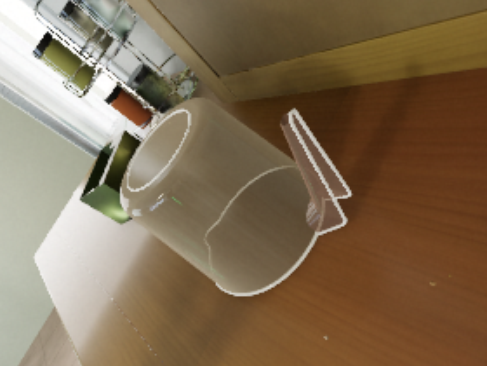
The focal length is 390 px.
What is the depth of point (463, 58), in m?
0.265
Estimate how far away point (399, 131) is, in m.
0.290
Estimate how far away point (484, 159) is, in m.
0.232
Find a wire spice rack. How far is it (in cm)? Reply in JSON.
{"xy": [180, 89], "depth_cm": 70.6}
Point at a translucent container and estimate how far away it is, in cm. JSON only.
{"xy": [251, 196], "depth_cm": 26.8}
